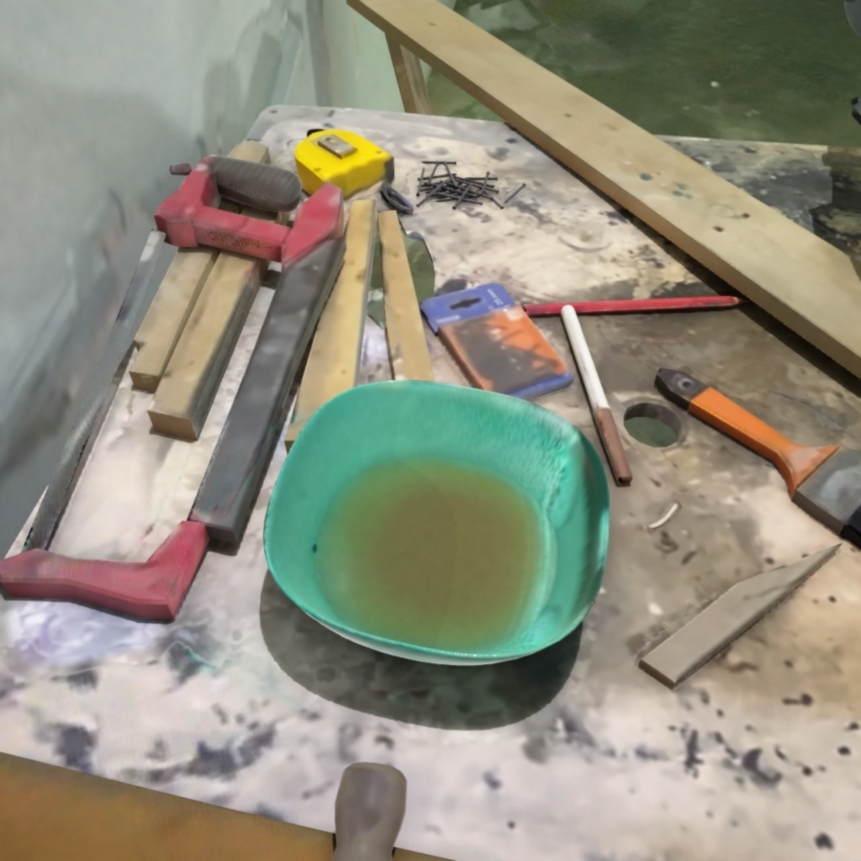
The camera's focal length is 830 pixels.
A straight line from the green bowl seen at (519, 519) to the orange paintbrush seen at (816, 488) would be 0.181 metres long.
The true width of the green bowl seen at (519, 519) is 0.173 metres.
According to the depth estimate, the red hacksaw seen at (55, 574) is 0.432 metres from the camera.
